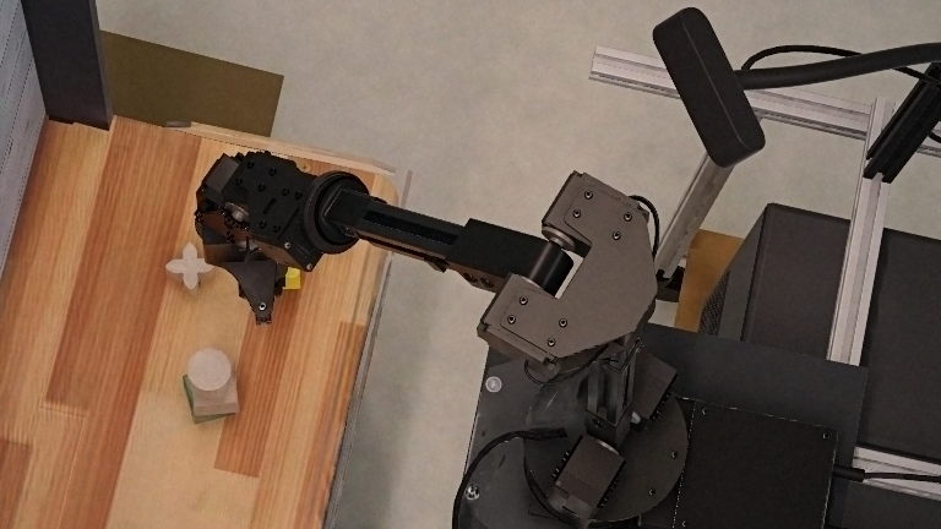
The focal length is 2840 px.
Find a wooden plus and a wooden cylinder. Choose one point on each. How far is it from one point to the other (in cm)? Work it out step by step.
Wooden plus: at (195, 268), depth ~ 188.4 cm
Wooden cylinder: at (204, 376), depth ~ 180.1 cm
Difference in the image plane ~ 7.0 cm
Depth difference = 188.4 - 180.1 = 8.3 cm
Straight-line distance = sqrt(difference in the image plane**2 + depth difference**2) = sqrt(7.0**2 + 8.3**2) = 10.9 cm
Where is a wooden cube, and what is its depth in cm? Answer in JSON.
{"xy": [202, 407], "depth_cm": 183.0}
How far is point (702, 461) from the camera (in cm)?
181.0
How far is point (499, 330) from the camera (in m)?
1.477
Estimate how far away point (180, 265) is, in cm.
188.4
